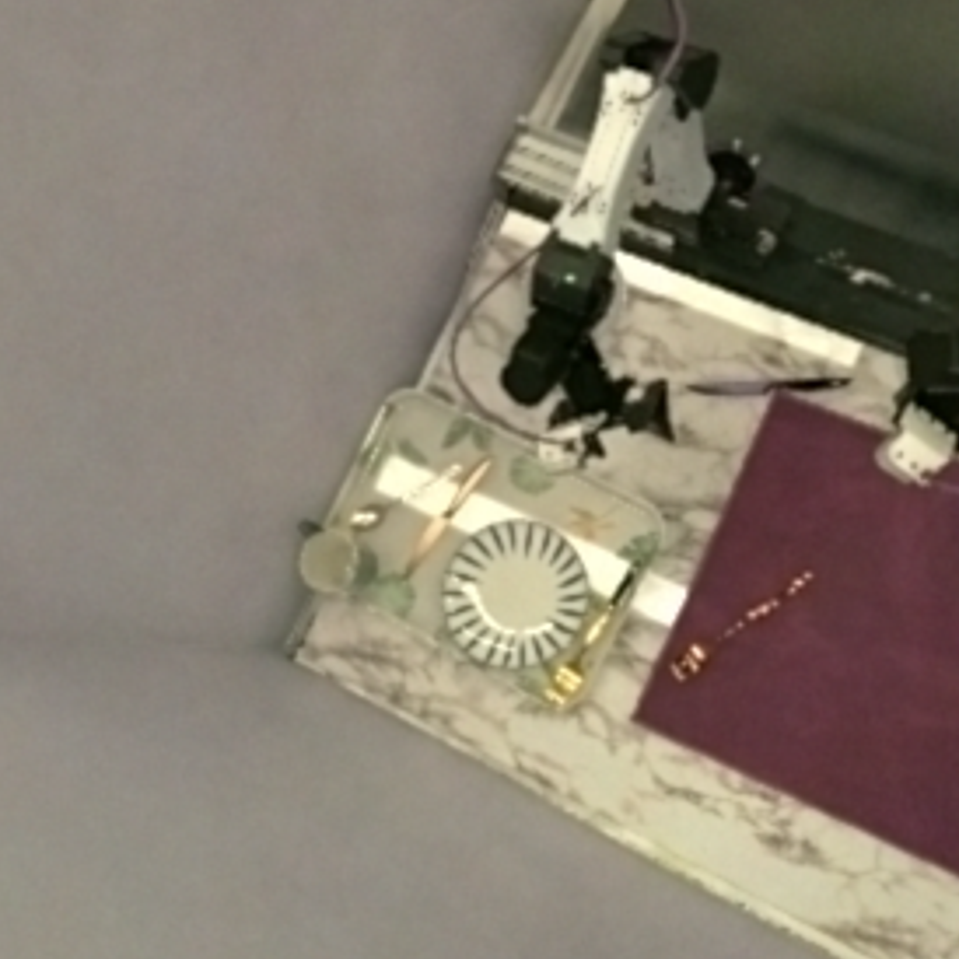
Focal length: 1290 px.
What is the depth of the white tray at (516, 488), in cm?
186.3
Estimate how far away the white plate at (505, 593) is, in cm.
175.4
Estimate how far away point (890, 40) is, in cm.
168.4
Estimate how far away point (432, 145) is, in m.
1.647
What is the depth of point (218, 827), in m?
1.070
